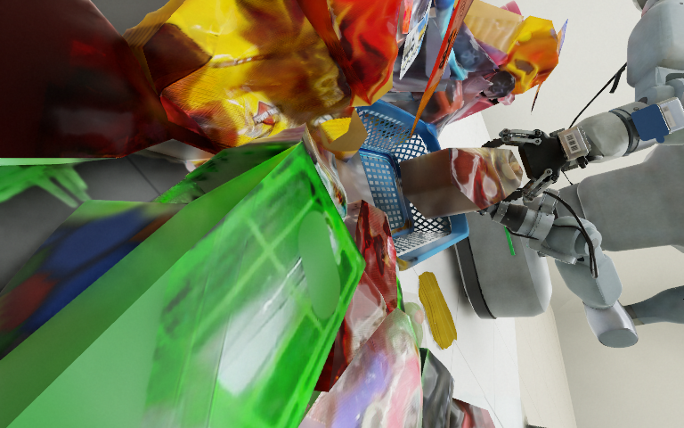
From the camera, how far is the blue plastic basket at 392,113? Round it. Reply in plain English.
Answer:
Estimated at 60 centimeters.
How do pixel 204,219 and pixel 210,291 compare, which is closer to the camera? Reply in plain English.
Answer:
The nearer one is pixel 210,291.
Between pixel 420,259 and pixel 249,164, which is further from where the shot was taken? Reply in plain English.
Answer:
That would be pixel 420,259.
